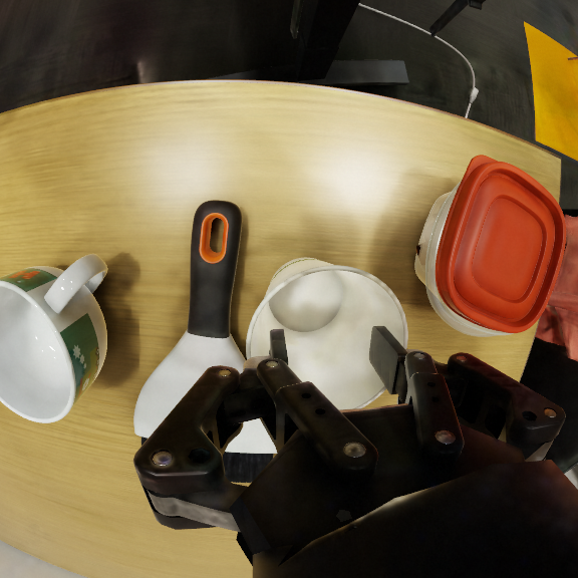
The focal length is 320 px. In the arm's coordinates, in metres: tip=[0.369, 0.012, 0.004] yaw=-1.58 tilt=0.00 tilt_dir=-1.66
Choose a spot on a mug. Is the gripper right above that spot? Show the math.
Mug: at (52, 365)
Spot straight below the gripper: (305, 296)
Gap right in the picture ≈ -0.245 m
Gap up in the picture ≈ -0.066 m
Picture right, in the arm's axes = (cos(yaw), sin(yaw)) = (cos(-1.58), sin(-1.58)) = (-0.009, -1.000)
Picture up, in the arm's axes = (-sin(yaw), cos(yaw)) = (1.000, -0.009)
Move = gap right * picture right + gap up * picture up = -0.245 * (-0.009, -1.000) + (-0.066) * (1.000, -0.009) = (-0.064, 0.246) m
Target = tip + move = (0.369, 0.012) + (-0.064, 0.246) = (0.305, 0.258) m
Length of the move = sqrt((-0.064)^2 + 0.246^2) = 0.254 m
Lined up (within 0.02 m)? 0.254 >= 0.02, so no
